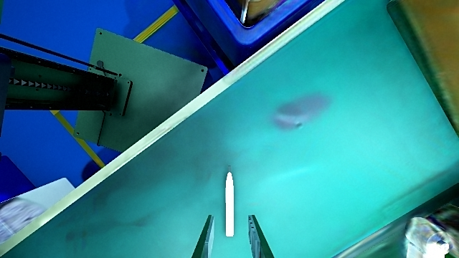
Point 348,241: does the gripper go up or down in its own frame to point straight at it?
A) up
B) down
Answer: B
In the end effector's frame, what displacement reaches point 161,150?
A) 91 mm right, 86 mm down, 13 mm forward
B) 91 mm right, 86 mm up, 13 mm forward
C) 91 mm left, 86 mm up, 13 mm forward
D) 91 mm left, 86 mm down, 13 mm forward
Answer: C
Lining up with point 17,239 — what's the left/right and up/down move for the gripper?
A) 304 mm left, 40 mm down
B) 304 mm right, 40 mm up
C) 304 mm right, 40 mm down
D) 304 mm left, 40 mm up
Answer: A
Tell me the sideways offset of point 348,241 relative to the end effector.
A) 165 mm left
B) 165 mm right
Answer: B
